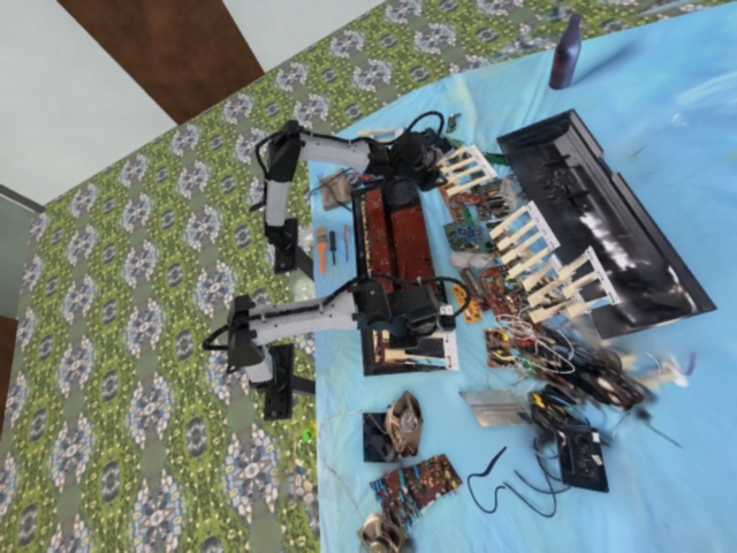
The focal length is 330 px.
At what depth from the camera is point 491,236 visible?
0.928m

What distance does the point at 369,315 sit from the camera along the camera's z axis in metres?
0.568

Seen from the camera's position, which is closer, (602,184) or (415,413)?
(415,413)

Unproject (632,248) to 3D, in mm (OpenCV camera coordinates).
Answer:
(666, -71, 835)

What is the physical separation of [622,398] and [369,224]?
0.780 meters

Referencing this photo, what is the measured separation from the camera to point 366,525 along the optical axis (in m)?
0.739

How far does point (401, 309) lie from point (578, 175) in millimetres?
733

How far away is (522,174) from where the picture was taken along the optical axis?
1.010 m

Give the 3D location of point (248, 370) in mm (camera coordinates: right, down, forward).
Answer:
(-268, 209, 738)

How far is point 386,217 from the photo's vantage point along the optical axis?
1.090 metres

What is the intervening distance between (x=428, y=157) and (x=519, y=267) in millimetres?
388

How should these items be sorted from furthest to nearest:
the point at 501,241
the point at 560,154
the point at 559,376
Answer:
the point at 560,154 > the point at 501,241 > the point at 559,376

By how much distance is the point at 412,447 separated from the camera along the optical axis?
778 mm

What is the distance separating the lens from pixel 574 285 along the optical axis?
0.757 m

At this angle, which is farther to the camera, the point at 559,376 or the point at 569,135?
the point at 569,135

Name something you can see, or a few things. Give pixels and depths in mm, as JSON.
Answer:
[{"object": "metallic speaker", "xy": [390, 540], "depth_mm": 716}, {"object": "black plastic adaptor", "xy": [579, 441], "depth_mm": 680}, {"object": "green circuit board", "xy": [464, 242], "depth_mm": 956}]

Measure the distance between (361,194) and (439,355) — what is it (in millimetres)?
614

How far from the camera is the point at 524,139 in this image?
1.052 m
